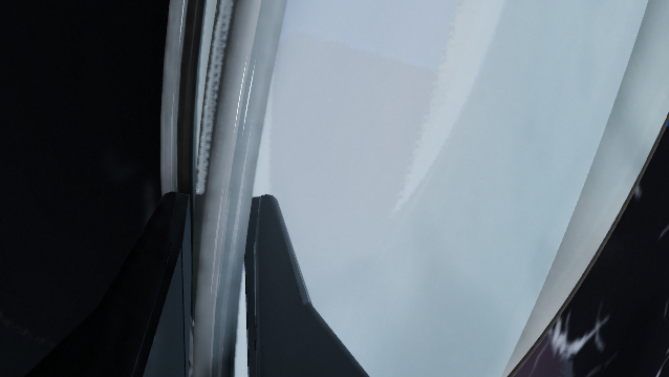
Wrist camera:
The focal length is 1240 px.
Operator: Of the surface at (566, 8) and the surface at (375, 4), which lies nearer to the camera?
Robot: The surface at (375, 4).
Operator: How far is the surface at (331, 15) from where the picture was taken? Round it.
Robot: 18 cm.
Operator: Checking: how far is the surface at (410, 205) from my camera right now? Round it.
Robot: 26 cm.
